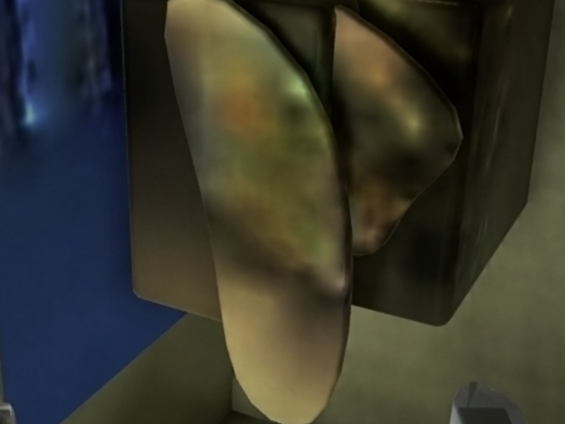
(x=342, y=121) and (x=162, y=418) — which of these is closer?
(x=342, y=121)

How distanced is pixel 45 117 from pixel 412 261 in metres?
0.096

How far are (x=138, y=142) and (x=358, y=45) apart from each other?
61 millimetres

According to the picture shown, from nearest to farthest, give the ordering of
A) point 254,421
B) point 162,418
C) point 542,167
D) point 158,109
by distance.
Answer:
point 158,109 → point 542,167 → point 162,418 → point 254,421

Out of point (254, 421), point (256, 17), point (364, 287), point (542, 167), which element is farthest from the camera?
point (254, 421)

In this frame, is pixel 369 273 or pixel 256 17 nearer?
pixel 256 17

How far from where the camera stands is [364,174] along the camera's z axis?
22.0cm

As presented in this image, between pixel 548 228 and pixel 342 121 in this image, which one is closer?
pixel 342 121

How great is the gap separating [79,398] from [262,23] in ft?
0.364

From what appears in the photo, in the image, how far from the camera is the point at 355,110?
21.5 centimetres

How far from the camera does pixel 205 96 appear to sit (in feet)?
0.695

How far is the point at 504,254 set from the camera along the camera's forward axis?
32.9 cm

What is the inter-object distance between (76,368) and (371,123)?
0.328 feet

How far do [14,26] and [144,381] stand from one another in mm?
169

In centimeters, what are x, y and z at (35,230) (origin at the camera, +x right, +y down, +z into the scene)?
(-5.7, 0.4, 22.1)

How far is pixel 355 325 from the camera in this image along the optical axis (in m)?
0.367

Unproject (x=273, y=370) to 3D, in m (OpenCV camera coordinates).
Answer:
(-0.002, 0.038, 0.232)

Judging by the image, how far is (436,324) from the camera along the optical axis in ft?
0.809

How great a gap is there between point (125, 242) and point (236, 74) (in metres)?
0.070

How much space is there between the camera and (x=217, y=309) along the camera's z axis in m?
0.244

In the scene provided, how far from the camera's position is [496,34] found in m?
0.230

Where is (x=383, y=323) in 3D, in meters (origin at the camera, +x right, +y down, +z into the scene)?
(0.037, 0.041, 0.361)

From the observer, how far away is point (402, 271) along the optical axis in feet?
0.802
